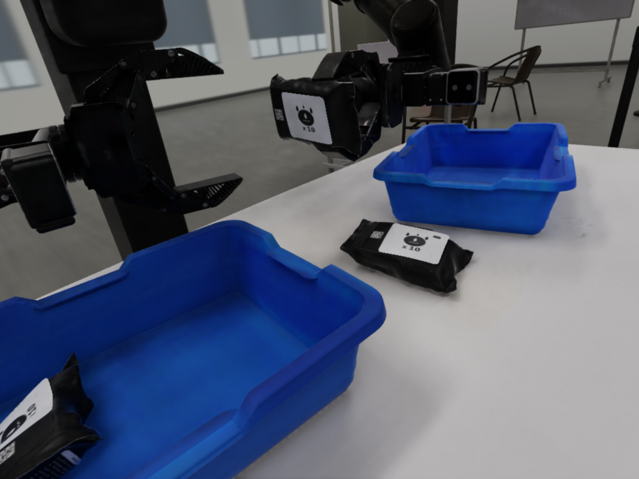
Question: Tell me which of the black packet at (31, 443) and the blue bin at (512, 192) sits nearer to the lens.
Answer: the black packet

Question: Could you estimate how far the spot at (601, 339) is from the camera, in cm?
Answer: 30.9 cm

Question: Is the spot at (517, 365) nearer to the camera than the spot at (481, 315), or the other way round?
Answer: the spot at (517, 365)

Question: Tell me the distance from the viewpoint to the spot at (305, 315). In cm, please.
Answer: 32.7 cm

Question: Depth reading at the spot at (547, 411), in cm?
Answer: 25.7 cm

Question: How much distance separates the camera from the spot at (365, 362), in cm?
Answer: 31.4 cm

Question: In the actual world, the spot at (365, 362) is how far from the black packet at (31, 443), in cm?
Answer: 22.4 cm

